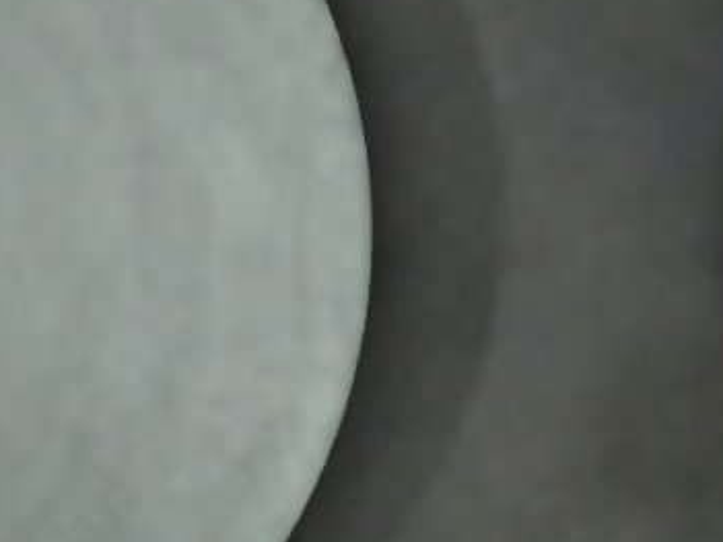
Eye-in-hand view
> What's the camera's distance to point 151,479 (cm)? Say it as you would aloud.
twenty centimetres
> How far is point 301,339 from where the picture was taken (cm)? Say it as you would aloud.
twenty centimetres
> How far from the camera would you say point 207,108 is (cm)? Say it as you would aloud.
nineteen centimetres
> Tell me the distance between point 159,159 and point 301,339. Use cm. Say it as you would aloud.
three centimetres
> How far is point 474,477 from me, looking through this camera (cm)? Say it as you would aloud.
twenty-three centimetres
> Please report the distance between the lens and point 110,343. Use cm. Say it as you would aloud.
twenty centimetres
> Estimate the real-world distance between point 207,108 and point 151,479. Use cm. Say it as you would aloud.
four centimetres
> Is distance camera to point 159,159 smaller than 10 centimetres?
no
